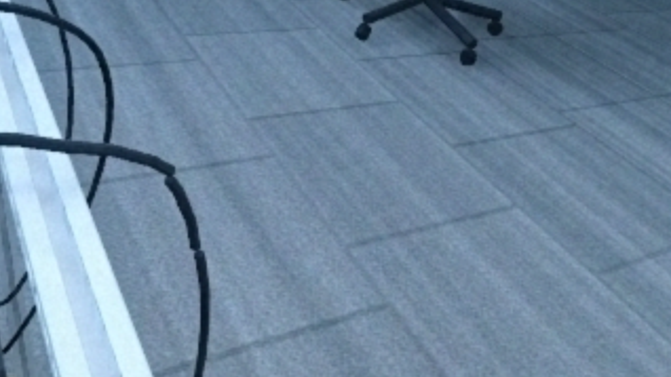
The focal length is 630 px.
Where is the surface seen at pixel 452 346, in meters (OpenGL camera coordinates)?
(0.206, -0.284, -1.139)

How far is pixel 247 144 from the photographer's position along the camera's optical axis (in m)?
1.516

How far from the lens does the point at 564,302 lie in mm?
1299

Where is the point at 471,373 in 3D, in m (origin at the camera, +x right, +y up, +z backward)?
(0.231, -0.321, -1.098)

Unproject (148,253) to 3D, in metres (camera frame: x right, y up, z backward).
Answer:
(-0.355, -0.124, -1.157)

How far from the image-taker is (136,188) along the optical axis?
1.298 metres

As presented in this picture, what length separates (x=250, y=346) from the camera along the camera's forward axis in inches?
40.94

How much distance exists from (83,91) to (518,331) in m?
1.165

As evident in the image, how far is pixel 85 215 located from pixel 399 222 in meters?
1.232

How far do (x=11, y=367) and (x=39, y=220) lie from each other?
0.876m

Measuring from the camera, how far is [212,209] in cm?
129.6

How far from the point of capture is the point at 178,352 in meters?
0.998

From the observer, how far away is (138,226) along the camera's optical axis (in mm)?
1209

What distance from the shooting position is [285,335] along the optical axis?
1.074 meters

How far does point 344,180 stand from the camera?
148.0 centimetres
